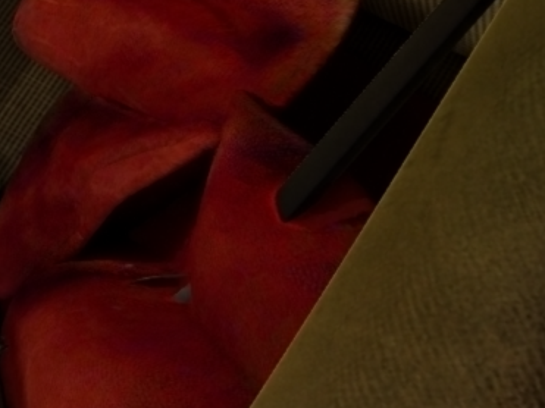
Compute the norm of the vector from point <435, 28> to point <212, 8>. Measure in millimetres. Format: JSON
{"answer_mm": 241}
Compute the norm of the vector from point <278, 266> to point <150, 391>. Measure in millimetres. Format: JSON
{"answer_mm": 115}
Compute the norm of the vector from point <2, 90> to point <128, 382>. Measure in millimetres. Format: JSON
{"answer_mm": 362}
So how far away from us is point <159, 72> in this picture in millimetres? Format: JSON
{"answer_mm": 1223}
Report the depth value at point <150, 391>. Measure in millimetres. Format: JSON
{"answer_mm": 1125}
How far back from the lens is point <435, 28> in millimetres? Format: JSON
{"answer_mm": 1071}
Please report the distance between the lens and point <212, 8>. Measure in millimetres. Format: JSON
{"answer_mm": 1261}
